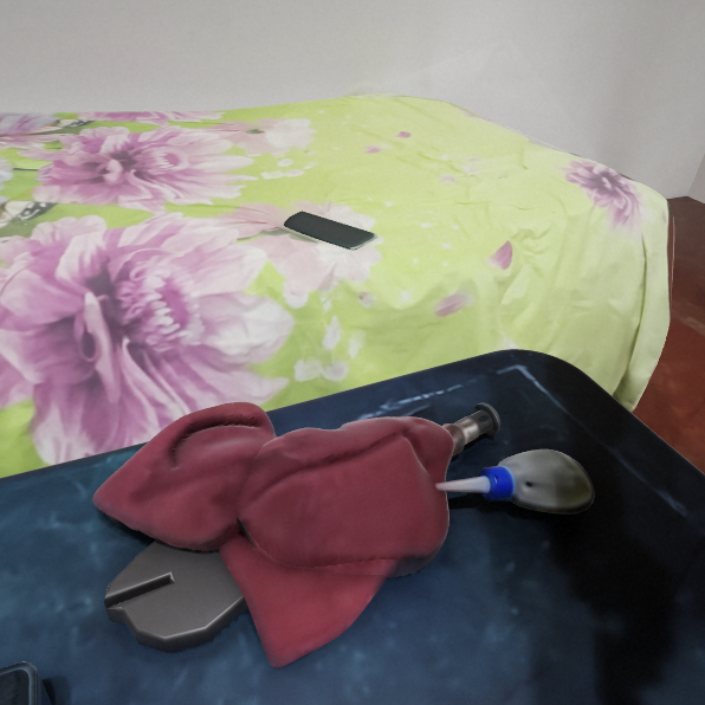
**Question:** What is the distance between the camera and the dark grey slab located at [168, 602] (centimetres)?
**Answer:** 23.0 cm or so.

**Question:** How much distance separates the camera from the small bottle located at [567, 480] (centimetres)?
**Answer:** The depth is 27.2 cm.

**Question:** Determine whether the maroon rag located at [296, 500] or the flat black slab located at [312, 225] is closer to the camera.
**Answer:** The maroon rag, by the look of it.

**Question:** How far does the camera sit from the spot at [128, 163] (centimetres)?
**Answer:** The camera is 107.3 cm from the spot at [128, 163].

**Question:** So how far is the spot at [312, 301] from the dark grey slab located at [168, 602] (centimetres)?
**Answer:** Straight line: 58.4 cm.

